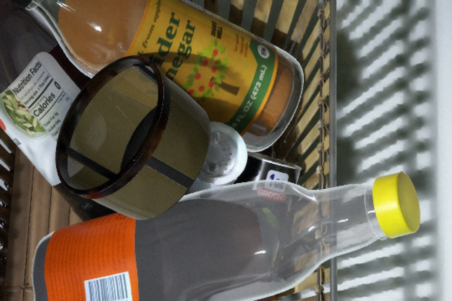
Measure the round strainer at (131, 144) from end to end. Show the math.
Real span ≈ 8.4 cm
Endpoints: (102, 204), (166, 76)
Apparent span = √((166 - 102)² + (204 - 76)²) = 143 px
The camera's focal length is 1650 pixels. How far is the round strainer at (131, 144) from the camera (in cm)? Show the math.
Depth = focal length · real span / apparent span = 1650 · 8.4 / 143 = 96.9 cm
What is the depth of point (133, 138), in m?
1.024
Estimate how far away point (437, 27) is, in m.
1.131
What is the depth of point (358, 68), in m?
1.121
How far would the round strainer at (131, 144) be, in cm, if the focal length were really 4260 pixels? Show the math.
Depth = focal length · real span / apparent span = 4260 · 8.4 / 143 = 250.2 cm
